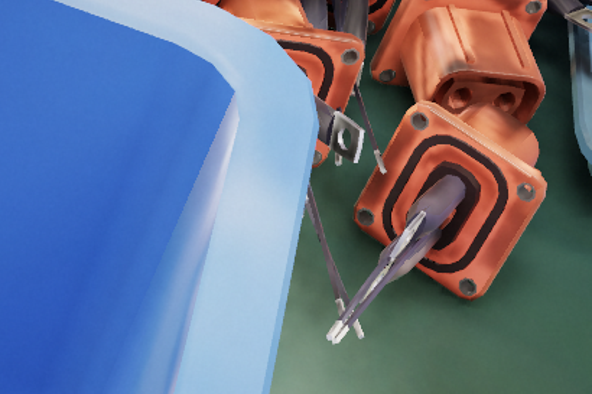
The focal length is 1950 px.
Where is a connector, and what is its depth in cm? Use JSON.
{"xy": [445, 175], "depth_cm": 46.1}
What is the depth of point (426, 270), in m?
0.475
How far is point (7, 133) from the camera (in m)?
0.259
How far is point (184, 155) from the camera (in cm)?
25.4
